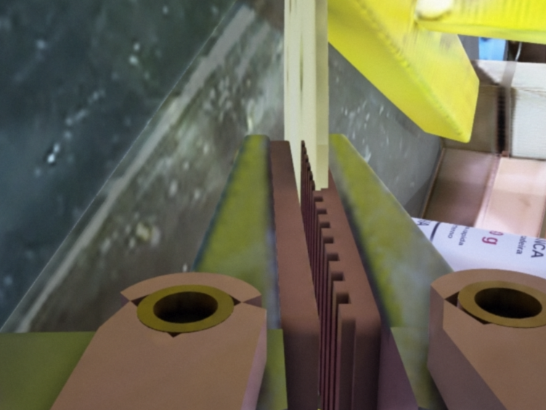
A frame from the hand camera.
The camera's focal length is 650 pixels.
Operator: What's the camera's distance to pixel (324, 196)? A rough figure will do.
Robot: 0.08 metres
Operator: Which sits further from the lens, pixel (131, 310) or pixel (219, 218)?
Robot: pixel (219, 218)
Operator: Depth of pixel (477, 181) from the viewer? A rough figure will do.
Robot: 0.59 metres
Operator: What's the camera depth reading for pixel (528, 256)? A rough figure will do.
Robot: 0.46 metres
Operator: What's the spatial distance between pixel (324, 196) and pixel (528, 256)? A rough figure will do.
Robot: 0.42 metres
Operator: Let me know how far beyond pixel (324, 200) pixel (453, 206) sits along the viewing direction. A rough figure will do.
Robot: 0.51 metres
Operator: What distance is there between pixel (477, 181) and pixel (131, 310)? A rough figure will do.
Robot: 0.59 metres
